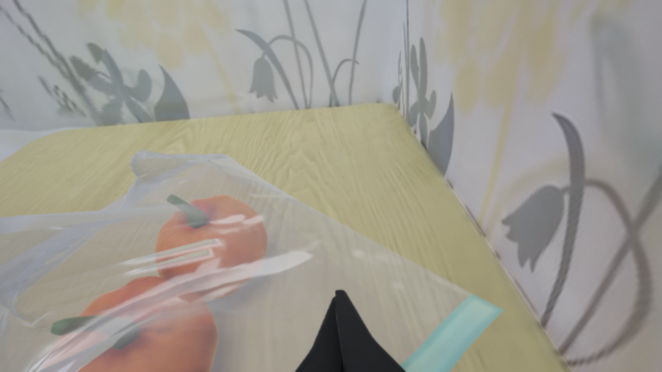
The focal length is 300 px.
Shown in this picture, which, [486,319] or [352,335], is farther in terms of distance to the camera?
[486,319]

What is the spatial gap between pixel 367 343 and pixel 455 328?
50 mm

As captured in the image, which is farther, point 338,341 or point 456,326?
point 456,326

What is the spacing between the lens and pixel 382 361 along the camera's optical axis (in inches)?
2.34

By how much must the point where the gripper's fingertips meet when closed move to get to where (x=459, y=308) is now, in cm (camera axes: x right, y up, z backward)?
(4.3, 0.0, 0.0)

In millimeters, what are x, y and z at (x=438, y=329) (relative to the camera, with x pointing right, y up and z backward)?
(37, -49, -102)

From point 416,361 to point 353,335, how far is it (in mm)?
39

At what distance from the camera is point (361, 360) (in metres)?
0.060

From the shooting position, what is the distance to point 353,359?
6.1 cm

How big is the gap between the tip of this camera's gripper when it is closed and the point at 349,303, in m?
0.019

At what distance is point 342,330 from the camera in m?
0.073

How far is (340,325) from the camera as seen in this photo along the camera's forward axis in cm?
7.6

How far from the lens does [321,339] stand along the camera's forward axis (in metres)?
0.074

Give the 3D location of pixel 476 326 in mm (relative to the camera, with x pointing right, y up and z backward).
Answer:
(49, -47, -99)

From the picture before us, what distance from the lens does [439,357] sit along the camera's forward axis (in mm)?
95

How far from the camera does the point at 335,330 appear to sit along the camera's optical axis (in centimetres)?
7.9

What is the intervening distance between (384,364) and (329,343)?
0.018 metres

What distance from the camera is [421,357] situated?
0.313 feet

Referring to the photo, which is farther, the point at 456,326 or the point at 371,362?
the point at 456,326

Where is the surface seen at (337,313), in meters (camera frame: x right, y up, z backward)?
(0.002, -0.036, -0.083)
